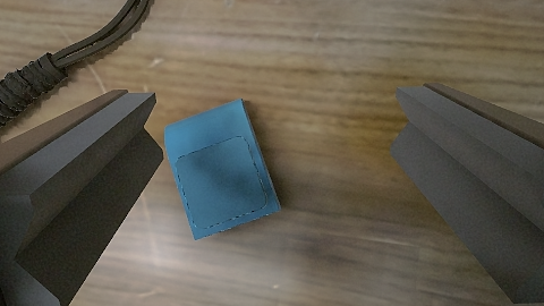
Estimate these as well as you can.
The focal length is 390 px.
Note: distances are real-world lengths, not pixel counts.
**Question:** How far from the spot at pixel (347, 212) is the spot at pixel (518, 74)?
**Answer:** 8.7 cm

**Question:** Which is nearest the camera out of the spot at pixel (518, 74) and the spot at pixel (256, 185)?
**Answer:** The spot at pixel (256, 185)

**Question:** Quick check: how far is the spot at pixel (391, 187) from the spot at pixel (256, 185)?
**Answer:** 5.6 cm

